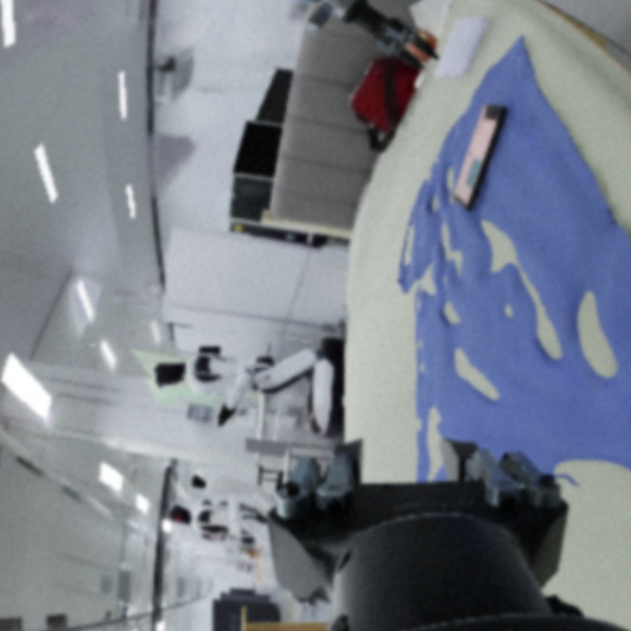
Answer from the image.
Input: Estimate the camera's range to the blue cloth at pixel <557, 223>. Reply in plain English.
Output: Measured from the camera, the blue cloth at pixel <557, 223> is 34.6 cm away.
Input: How far away from the viewer does the smartphone at pixel <469, 191> sit? Reply in plain English.
Output: Looking through the camera, the smartphone at pixel <469, 191> is about 54.3 cm away.
Input: In terms of depth, which comes first from the camera: the white packet at pixel <428, 18> or the dark red bag at pixel <375, 99>? Reply in plain English.
Output: Of the white packet at pixel <428, 18> and the dark red bag at pixel <375, 99>, the camera is closer to the white packet.
Input: Please tell me the depth of point <398, 508> as seen from the camera. Reply in plain English.
Output: Point <398, 508> appears at a camera distance of 11.0 cm.
